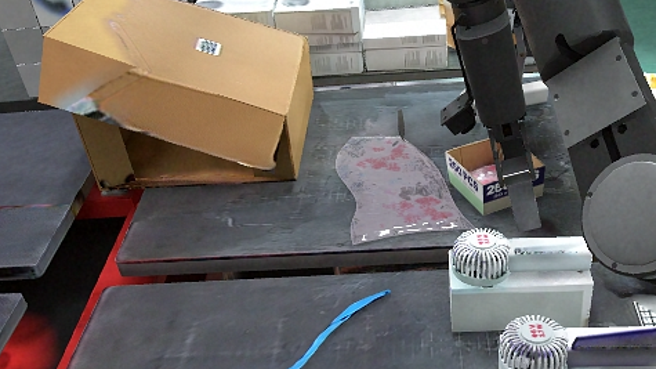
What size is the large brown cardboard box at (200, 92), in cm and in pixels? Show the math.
Physical size ≈ 37.8 cm
Opposite edges: (40, 79), (311, 102)
Size in the image = sqrt((311 - 40)^2 + (102 - 79)^2) = 272 px
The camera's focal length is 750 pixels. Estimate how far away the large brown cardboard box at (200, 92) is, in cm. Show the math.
Distance from the camera = focal length * physical size / size in the image = 750 * 37.8 / 272 = 104.2 cm
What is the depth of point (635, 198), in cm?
43.2
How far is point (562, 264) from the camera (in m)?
0.761
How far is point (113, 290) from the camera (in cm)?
90.8
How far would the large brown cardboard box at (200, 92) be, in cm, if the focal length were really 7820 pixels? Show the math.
Distance from the camera = focal length * physical size / size in the image = 7820 * 37.8 / 272 = 1086.8 cm
